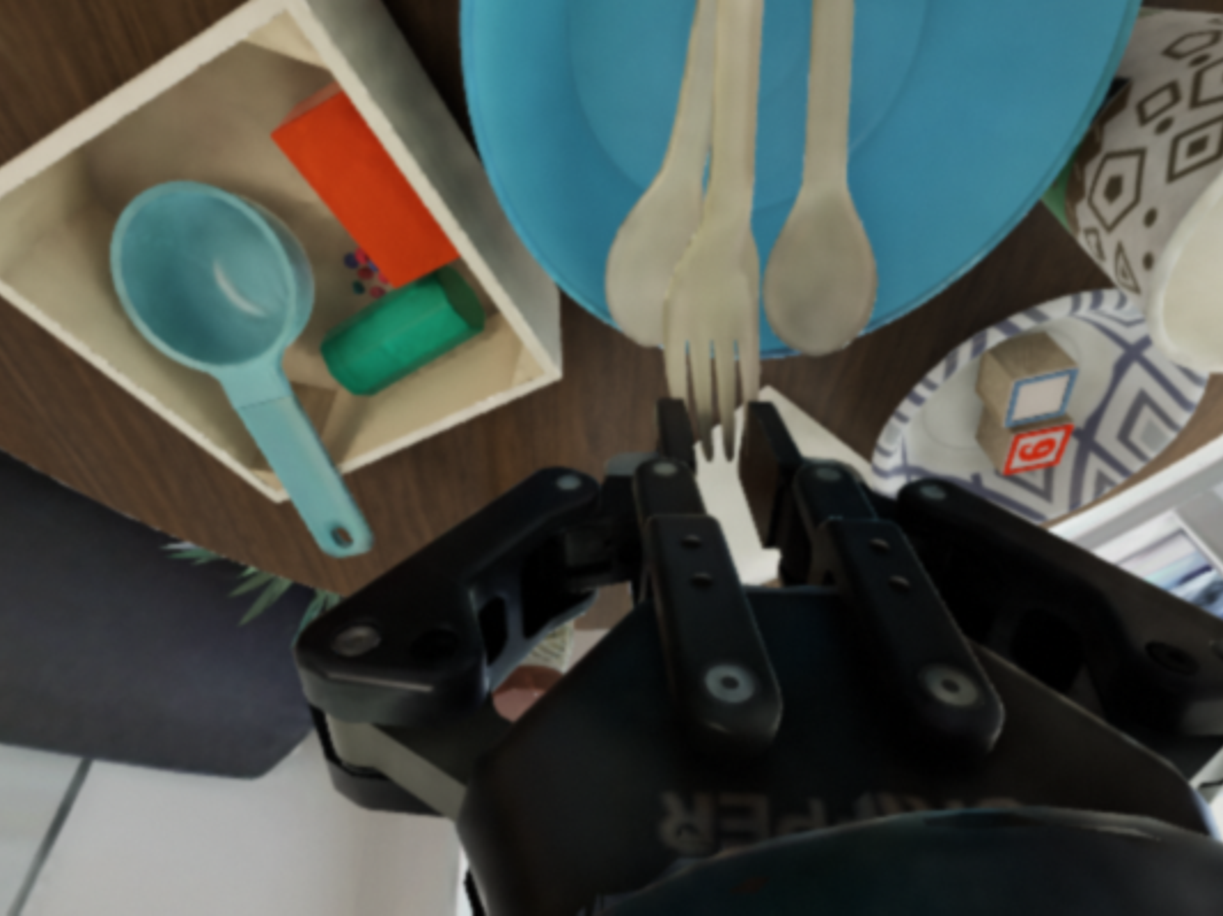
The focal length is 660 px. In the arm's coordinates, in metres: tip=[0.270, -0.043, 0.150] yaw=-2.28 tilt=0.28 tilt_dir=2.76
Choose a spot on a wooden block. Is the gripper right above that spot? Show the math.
Wooden block: at (1015, 363)
Spot straight below the gripper: (670, 290)
Error right in the image ≈ 0.174 m
Error up in the image ≈ -0.058 m
Image right, in the arm's axes = (cos(yaw), sin(yaw)) = (cos(-2.28), sin(-2.28)) = (-0.651, -0.759)
Image up, in the arm's axes = (-sin(yaw), cos(yaw)) = (0.759, -0.651)
Move = error right · image right + error up · image up = 0.174 · (-0.651, -0.759) + (-0.058) · (0.759, -0.651) = (-0.157, -0.094) m
Goal = tip + move = (0.270, -0.043) + (-0.157, -0.094) = (0.113, -0.137) m
Distance to move = √((-0.157)² + (-0.094)²) = 0.183 m
Lined up (within 0.02 m)? 0.183 ≥ 0.02, so no
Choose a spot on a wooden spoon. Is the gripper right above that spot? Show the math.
Wooden spoon: at (836, 253)
Spot straight below the gripper: (670, 290)
Error right in the image ≈ 0.058 m
Error up in the image ≈ 0.011 m
Image right, in the arm's axes = (cos(yaw), sin(yaw)) = (cos(-2.28), sin(-2.28)) = (-0.651, -0.759)
Image up, in the arm's axes = (-sin(yaw), cos(yaw)) = (0.759, -0.651)
Move = error right · image right + error up · image up = 0.058 · (-0.651, -0.759) + 0.011 · (0.759, -0.651) = (-0.029, -0.051) m
Goal = tip + move = (0.270, -0.043) + (-0.029, -0.051) = (0.241, -0.094) m
Distance to move = √((-0.029)² + (-0.051)²) = 0.059 m
Lined up (within 0.02 m)? 0.059 ≥ 0.02, so no
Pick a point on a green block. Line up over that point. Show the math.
Green block: at (441, 292)
Spot straight below the gripper: (670, 290)
Error right in the image ≈ -0.081 m
Error up in the image ≈ -0.017 m
Image right, in the arm's axes = (cos(yaw), sin(yaw)) = (cos(-2.28), sin(-2.28)) = (-0.651, -0.759)
Image up, in the arm's axes = (-sin(yaw), cos(yaw)) = (0.759, -0.651)
Move = error right · image right + error up · image up = -0.081 · (-0.651, -0.759) + (-0.017) · (0.759, -0.651) = (0.040, 0.073) m
Goal = tip + move = (0.270, -0.043) + (0.040, 0.073) = (0.310, 0.030) m
Distance to move = √(0.040² + 0.073²) = 0.083 m
Already lined up (within 0.02 m)? 0.083 ≥ 0.02, so no
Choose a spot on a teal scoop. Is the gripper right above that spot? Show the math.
Teal scoop: at (253, 278)
Spot straight below the gripper: (670, 290)
Error right in the image ≈ -0.152 m
Error up in the image ≈ -0.018 m
Image right, in the arm's axes = (cos(yaw), sin(yaw)) = (cos(-2.28), sin(-2.28)) = (-0.651, -0.759)
Image up, in the arm's axes = (-sin(yaw), cos(yaw)) = (0.759, -0.651)
Move = error right · image right + error up · image up = -0.152 · (-0.651, -0.759) + (-0.018) · (0.759, -0.651) = (0.085, 0.127) m
Goal = tip + move = (0.270, -0.043) + (0.085, 0.127) = (0.355, 0.084) m
Distance to move = √(0.085² + 0.127²) = 0.153 m
Lined up (within 0.02 m)? 0.153 ≥ 0.02, so no
